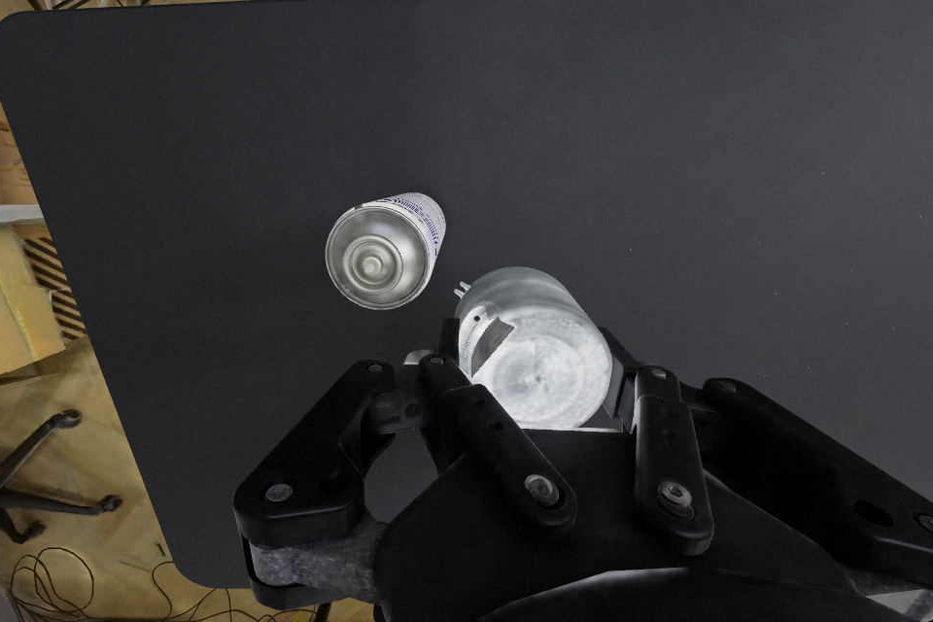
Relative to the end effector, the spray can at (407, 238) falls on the left.
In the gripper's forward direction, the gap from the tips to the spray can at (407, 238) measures 4.3 centimetres.
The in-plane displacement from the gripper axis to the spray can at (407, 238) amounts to 5.5 centimetres left and 3.6 centimetres up.
